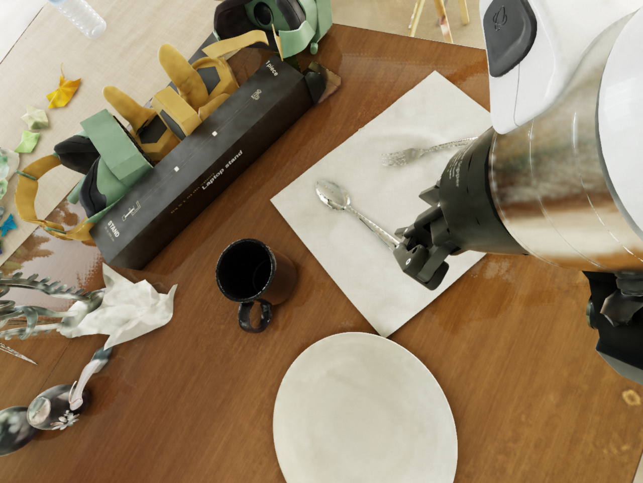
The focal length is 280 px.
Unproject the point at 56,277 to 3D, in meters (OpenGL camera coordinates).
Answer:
(-0.522, -0.071, -0.554)

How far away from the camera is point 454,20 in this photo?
140.9 centimetres

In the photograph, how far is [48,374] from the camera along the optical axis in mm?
500

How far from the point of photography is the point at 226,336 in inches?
17.30

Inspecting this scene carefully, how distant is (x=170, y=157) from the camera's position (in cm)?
47.3

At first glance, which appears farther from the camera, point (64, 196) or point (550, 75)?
point (64, 196)

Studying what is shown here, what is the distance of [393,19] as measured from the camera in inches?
59.16

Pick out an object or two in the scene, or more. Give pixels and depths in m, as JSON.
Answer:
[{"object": "crumpled white tissue", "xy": [132, 314], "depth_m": 0.465}, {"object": "long black box", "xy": [184, 173], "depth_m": 0.456}, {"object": "silver cutlery", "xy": [330, 193], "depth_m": 0.453}, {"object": "dark round ornament", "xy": [59, 396], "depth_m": 0.428}, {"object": "vr headset", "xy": [102, 165], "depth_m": 0.466}]

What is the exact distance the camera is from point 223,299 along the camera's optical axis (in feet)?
1.499

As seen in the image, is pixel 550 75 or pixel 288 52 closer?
pixel 550 75

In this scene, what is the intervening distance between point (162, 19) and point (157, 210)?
21.91 inches

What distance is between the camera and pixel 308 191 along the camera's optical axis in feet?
1.533

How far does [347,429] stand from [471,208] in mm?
330

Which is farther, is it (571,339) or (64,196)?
(64,196)

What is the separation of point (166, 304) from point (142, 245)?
0.106 m

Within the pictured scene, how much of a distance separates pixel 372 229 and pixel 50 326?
1.806 ft

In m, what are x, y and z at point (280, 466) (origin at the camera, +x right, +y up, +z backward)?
(-0.051, -0.277, -0.348)

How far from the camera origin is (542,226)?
0.336 feet
